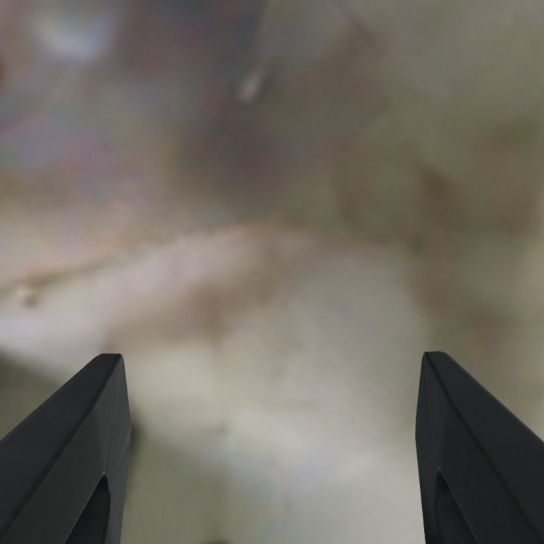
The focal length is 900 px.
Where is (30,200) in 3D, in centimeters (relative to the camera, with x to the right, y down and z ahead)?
(-5.3, -1.6, 19.9)

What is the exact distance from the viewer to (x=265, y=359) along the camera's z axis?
20.3 centimetres

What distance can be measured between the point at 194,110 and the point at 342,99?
0.033m

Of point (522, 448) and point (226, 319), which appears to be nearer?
point (522, 448)

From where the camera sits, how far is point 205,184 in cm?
19.9

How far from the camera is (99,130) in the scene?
198 millimetres

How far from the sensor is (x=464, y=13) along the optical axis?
195 mm

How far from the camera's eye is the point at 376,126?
19.8 cm

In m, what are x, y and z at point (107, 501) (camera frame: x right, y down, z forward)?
(-0.018, 0.026, 0.105)

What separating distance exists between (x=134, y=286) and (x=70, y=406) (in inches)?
4.25

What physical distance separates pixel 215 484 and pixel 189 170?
0.070m

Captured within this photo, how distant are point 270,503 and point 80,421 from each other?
0.123 m

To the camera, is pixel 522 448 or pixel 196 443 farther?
pixel 196 443

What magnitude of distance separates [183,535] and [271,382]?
0.039 m

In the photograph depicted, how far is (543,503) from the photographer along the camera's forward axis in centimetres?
7.3

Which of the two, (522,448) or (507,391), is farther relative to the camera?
(507,391)

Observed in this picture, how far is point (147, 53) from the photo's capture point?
19.6 cm

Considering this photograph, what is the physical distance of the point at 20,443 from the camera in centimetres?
8.6

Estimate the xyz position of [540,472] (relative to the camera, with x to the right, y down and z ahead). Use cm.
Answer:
(2.3, 1.7, 7.8)

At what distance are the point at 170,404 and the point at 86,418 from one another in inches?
4.45

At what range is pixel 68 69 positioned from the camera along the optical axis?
19.6 cm
